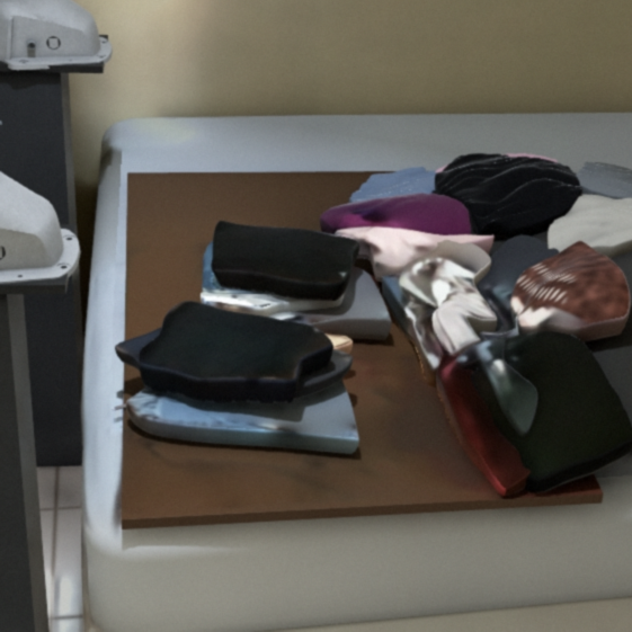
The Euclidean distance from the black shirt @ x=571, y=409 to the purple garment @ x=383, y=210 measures 0.56 meters.
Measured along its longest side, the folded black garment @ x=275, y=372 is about 0.23 meters.
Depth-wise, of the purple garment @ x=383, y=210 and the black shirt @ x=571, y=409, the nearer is the black shirt.
